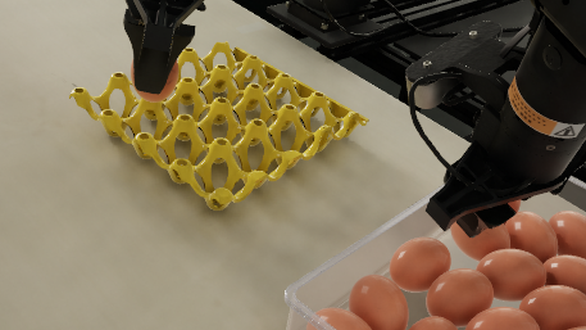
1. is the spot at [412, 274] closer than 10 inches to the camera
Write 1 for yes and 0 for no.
0
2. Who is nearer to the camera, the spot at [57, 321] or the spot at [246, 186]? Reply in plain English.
It looks like the spot at [57, 321] is nearer.
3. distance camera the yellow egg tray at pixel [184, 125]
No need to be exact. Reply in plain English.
Around 24 inches.
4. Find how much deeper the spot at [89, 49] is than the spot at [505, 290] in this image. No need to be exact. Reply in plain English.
Roughly 11 inches farther from the camera.
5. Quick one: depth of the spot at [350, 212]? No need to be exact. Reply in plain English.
About 25 inches.
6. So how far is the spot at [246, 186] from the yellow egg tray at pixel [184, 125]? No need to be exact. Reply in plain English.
Approximately 4 inches.
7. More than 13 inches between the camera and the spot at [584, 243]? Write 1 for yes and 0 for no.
1
